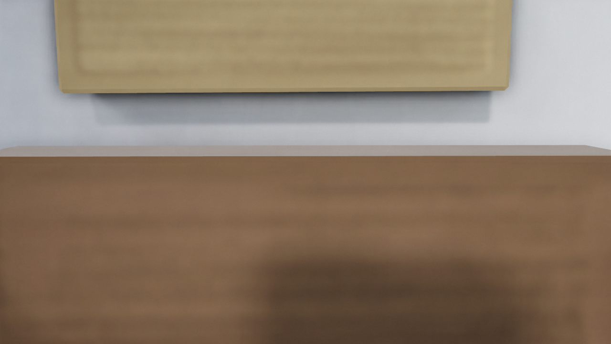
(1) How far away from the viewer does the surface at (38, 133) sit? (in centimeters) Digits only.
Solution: 10.5
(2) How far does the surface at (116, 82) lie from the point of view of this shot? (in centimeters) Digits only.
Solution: 9.0
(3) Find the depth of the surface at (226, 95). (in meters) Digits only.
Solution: 0.104
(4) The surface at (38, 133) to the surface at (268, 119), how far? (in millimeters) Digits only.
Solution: 39
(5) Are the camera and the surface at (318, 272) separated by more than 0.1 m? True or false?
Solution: false
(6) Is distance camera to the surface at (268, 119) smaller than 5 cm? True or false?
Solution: false
